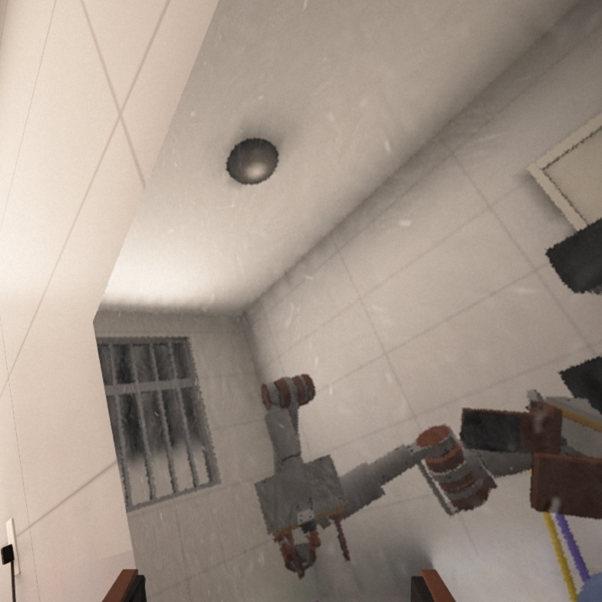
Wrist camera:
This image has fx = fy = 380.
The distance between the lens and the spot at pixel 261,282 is 25 cm.
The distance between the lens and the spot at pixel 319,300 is 21 cm.
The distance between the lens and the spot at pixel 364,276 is 19 cm.
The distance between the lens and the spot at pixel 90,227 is 47 cm.
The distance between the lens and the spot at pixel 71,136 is 51 cm.
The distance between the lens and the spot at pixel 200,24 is 30 cm.
